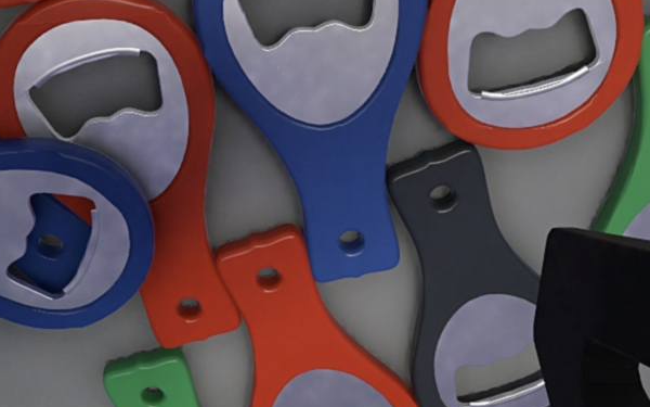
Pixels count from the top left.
**Question:** Give me the direct distance from the red bottle opener @ (163, 148) to the black bottle opener @ (481, 287). Report lengths in cm.
**Answer:** A string stretched from the red bottle opener @ (163, 148) to the black bottle opener @ (481, 287) would measure 8.8 cm.

**Question:** From the camera's point of view, which is nearer: the spot at pixel (419, 339) or the red bottle opener @ (163, 148)?
**Answer:** Checking the spot at pixel (419, 339) against the red bottle opener @ (163, 148), the one with less depth is the red bottle opener @ (163, 148).

**Question:** camera to the black bottle opener @ (481, 287) distance pls
Report lengths in cm.
**Answer:** The camera sees the black bottle opener @ (481, 287) at a depth of 24.2 cm.

**Question:** Which has the lower depth value, the spot at pixel (39, 8) or the spot at pixel (424, 153)?
**Answer:** Comparing how far the spot at pixel (39, 8) and the spot at pixel (424, 153) are from the camera, the nearer is the spot at pixel (39, 8).

**Question:** What is the depth value of the spot at pixel (60, 0) in cm?
**Answer:** Along the camera's viewing axis, the spot at pixel (60, 0) is 19.1 cm out.

**Question:** Where along the depth axis is the spot at pixel (203, 289), counting from the camera in cm?
**Answer:** The spot at pixel (203, 289) lies at roughly 23.2 cm from the camera.

**Question:** From the camera's point of view, is the spot at pixel (397, 397) or the spot at pixel (317, 109) farther away?
**Answer:** Between the spot at pixel (317, 109) and the spot at pixel (397, 397), the more distant from the lens is the spot at pixel (397, 397).

**Question:** What's the distance between the spot at pixel (39, 8) and the spot at pixel (397, 397) in cm?
**Answer:** The spot at pixel (39, 8) and the spot at pixel (397, 397) are 13.8 cm apart.

